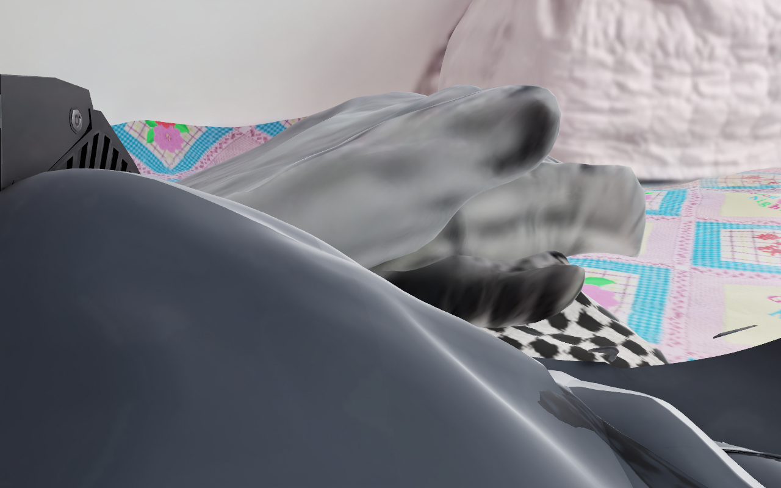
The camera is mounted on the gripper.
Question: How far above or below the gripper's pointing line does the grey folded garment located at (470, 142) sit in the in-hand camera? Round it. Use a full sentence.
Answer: The TCP, moving up or down in the tool frame to center on the grey folded garment, needs to go 2 inches up.

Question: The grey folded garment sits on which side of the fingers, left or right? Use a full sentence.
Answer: To reach the grey folded garment, the hand has to go right.

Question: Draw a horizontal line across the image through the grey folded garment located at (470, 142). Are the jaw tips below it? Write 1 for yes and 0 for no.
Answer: 1.

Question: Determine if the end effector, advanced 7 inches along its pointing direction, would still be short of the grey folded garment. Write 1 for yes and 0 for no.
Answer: 0

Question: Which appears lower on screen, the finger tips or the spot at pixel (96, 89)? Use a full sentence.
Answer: The finger tips are lower in the frame.

